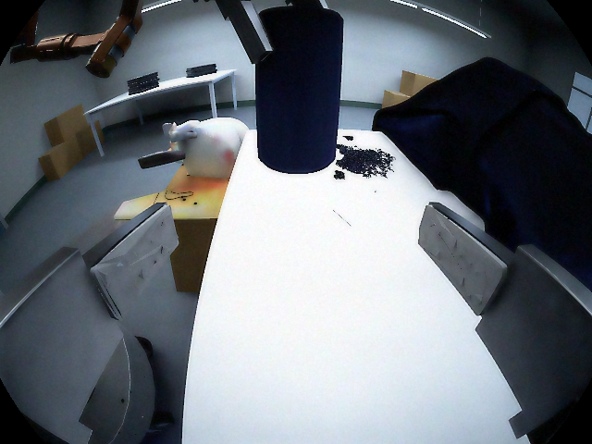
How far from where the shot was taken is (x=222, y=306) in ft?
0.767

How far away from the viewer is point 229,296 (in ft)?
0.801

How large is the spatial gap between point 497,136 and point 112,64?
696 millimetres

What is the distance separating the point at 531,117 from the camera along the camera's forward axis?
0.215 m

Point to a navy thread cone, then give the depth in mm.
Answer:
[293, 68], 110 mm

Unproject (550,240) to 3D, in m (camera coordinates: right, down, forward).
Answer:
(0.330, 0.023, 0.165)

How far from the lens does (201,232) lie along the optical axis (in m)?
0.744

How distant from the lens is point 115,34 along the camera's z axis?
0.221 m

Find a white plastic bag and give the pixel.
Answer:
(204, 152)

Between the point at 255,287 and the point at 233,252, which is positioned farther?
the point at 233,252

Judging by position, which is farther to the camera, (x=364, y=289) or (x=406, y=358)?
(x=364, y=289)

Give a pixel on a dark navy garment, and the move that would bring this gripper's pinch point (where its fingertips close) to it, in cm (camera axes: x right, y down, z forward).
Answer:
(492, 99), offset (34.8, -21.8, 18.9)

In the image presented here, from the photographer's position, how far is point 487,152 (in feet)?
0.913

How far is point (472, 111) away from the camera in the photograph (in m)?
0.287

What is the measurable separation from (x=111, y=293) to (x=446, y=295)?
316 millimetres

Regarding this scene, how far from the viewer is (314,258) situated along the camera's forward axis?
288 millimetres

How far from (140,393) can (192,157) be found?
2.370 ft

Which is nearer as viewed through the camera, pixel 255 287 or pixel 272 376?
pixel 272 376

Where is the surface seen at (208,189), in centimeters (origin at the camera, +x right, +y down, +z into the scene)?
(-25.4, -9.6, 63.4)

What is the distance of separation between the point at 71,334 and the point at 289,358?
0.670 feet
